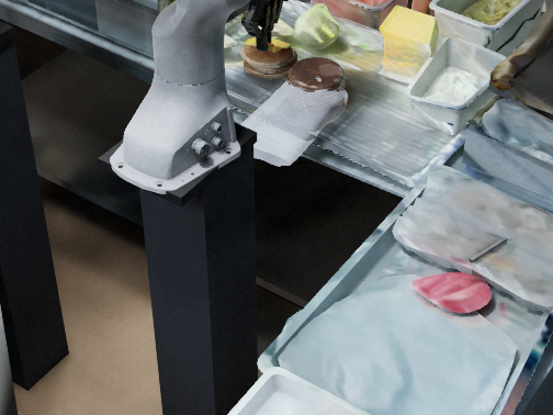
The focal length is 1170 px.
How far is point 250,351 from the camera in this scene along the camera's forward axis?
2292mm

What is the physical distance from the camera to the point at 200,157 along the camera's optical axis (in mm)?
1864

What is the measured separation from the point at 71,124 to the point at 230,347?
114.7 centimetres

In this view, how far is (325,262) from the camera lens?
2736mm

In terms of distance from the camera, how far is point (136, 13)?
7.645 ft

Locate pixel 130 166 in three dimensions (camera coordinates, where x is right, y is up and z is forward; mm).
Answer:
(-233, 66, 1860)

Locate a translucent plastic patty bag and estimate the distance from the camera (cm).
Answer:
(275, 139), 209.9 cm

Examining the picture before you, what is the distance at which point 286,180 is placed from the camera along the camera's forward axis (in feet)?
9.713

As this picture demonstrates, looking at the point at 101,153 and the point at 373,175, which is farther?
the point at 101,153

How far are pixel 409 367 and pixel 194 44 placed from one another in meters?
0.577

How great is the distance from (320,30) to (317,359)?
86.8cm

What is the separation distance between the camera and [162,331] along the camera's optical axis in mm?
2208

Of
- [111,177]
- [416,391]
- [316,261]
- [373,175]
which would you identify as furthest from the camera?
[111,177]

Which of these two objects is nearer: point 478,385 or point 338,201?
point 478,385

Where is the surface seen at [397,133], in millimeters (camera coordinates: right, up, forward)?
(227, 139, 2185)

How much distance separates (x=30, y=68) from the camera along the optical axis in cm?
336.1

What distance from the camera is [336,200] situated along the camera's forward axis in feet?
9.525

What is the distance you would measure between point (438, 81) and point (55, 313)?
105.1cm
